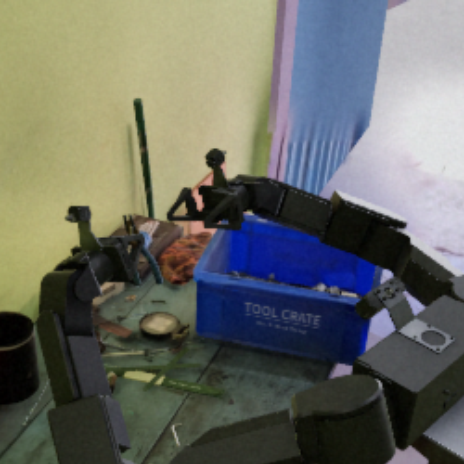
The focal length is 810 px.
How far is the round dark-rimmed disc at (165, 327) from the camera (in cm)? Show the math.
Actual size ≈ 10.5 cm
Opposite edges: (139, 327), (186, 327)
Size in the image = 186 - 139 = 47 px
Distance from the camera = focal length × actual size / size in the image = 810 × 10.5 / 47 = 181.0 cm
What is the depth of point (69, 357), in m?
1.201
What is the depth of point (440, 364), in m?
1.227
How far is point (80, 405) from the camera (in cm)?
115.5
